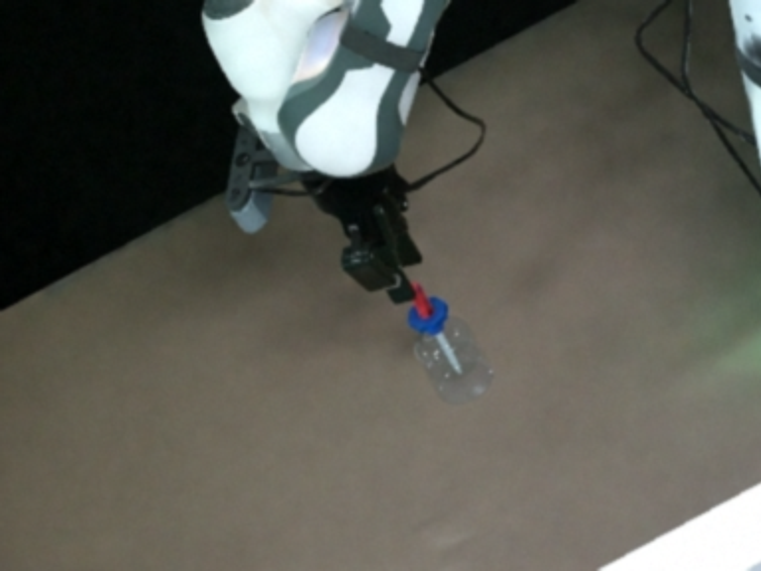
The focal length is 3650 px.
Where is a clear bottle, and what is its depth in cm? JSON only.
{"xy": [454, 342], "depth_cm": 321.0}
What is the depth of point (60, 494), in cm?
336.0
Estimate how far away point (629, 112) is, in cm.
343.8
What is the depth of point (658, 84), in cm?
344.9
